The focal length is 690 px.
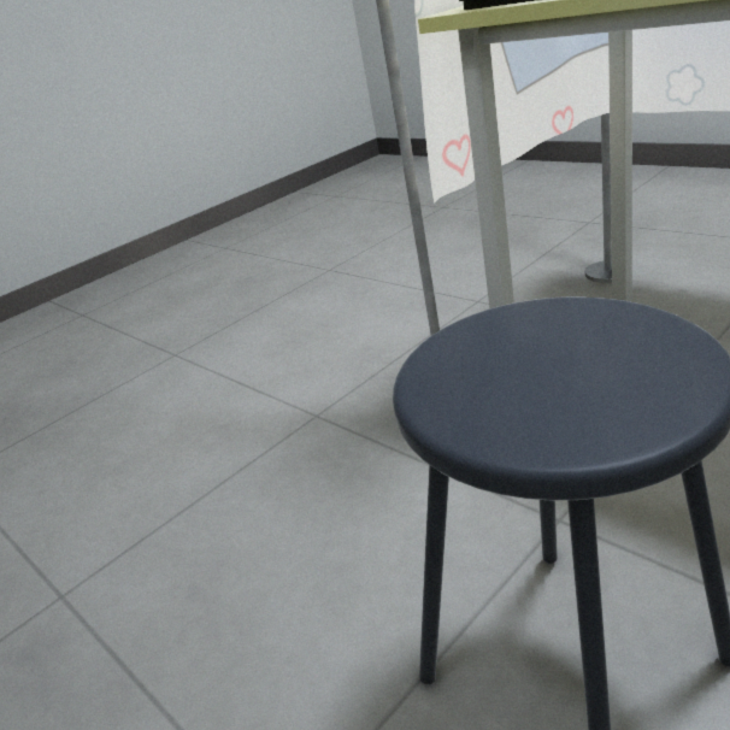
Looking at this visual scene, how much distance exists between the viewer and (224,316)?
209.0 cm

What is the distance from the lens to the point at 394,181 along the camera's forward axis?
301.9cm

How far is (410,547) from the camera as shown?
1.126m

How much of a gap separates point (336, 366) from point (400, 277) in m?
0.514

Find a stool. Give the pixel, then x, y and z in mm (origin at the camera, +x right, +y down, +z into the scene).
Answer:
[630, 421], at (221, 47, 569)

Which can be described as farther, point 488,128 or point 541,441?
point 488,128

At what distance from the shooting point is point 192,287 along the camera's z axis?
2.357 m

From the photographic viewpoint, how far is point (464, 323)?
2.534 ft

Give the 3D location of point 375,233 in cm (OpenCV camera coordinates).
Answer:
(3.7, -47.8, 248.0)

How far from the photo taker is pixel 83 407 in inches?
69.18

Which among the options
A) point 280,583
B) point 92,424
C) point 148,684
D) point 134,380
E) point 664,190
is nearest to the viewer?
point 148,684

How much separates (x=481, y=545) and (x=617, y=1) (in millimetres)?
797

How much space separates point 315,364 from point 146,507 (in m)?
0.554

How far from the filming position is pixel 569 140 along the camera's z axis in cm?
274.4

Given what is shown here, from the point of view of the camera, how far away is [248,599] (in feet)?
3.602

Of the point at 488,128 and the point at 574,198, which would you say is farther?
the point at 574,198

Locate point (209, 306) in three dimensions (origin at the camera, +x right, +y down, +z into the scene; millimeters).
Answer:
(-494, -185, 2179)

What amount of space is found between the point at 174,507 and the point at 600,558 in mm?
785
